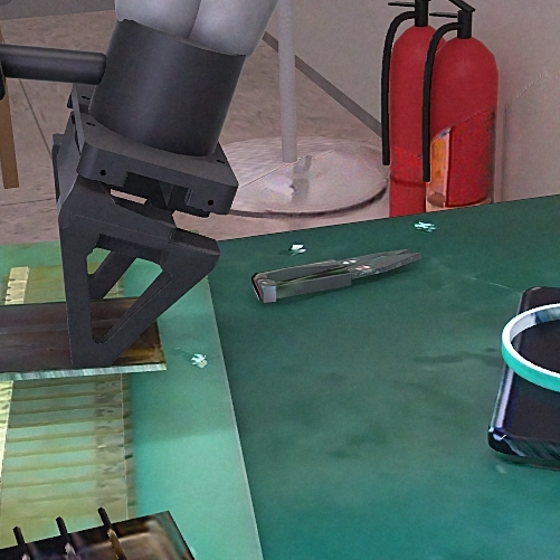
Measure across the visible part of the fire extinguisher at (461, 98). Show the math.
True size: about 14.5 cm
Edges: (422, 97), (498, 100)
Size in the image = sqrt((498 - 422)^2 + (100 - 97)^2) = 76 px
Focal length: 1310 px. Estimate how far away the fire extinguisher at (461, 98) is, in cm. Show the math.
Distance from the camera = focal length * true size / size in the image = 1310 * 14.5 / 76 = 249.9 cm
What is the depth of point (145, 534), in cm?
35.7
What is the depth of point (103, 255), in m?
0.754
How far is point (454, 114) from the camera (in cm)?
249.9
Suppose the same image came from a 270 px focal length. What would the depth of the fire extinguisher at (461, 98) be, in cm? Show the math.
Distance from the camera = focal length * true size / size in the image = 270 * 14.5 / 76 = 51.5 cm
